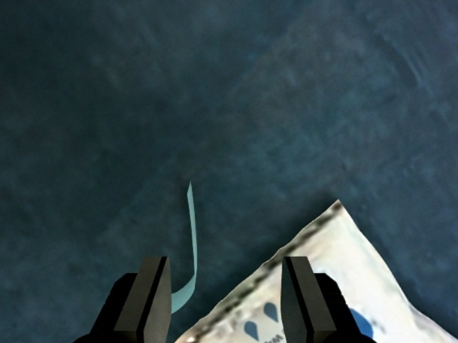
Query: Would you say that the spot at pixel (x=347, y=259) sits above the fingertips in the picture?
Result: Yes
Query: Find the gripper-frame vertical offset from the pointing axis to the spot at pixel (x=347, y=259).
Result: 1.1 inches down
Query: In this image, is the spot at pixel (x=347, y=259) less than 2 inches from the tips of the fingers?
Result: No
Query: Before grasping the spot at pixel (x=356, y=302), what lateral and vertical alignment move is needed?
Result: 2.5 inches to the right / 1.9 inches down
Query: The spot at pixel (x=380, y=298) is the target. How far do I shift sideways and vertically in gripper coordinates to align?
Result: 2.9 inches to the right / 1.9 inches down
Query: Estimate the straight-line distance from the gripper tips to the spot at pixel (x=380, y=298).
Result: 4.4 inches
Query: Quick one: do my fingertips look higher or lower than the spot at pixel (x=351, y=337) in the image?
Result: Higher
